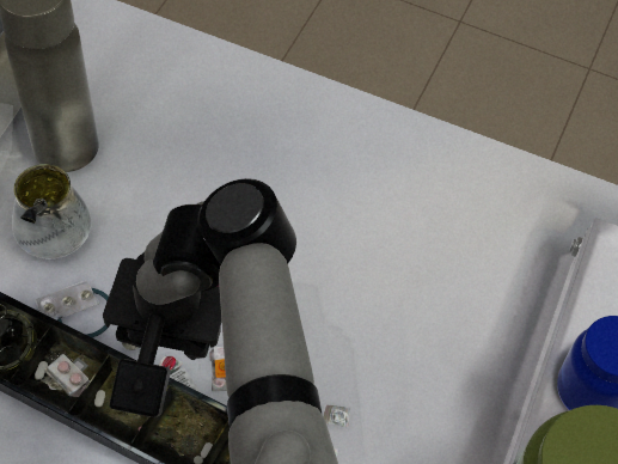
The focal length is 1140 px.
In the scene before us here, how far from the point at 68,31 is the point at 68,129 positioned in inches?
5.36

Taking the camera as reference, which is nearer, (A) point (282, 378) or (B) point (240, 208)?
(A) point (282, 378)

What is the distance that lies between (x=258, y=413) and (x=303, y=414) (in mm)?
29

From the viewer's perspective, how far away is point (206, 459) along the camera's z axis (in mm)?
1081

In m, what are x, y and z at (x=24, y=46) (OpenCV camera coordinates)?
(-0.277, -0.181, 1.115)

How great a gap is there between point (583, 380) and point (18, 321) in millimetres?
560

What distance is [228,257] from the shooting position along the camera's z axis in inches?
33.36

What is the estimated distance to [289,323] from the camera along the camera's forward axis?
0.807m

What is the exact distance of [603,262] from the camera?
3.785 feet

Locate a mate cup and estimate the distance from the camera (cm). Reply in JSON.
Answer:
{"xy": [50, 232], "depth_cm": 118.3}

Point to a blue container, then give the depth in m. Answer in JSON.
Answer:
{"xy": [616, 364], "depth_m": 0.985}

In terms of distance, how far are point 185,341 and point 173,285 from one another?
0.119m

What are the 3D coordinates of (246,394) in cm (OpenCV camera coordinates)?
(-4.1, 10.8, 76.7)

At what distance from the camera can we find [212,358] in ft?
3.833

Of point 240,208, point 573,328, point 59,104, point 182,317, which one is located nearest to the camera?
point 240,208

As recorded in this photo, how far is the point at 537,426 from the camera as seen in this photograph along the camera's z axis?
1.054 meters

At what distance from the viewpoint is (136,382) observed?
3.129 ft

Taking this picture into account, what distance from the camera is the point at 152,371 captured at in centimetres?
95.5

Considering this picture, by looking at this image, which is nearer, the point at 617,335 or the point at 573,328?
the point at 617,335
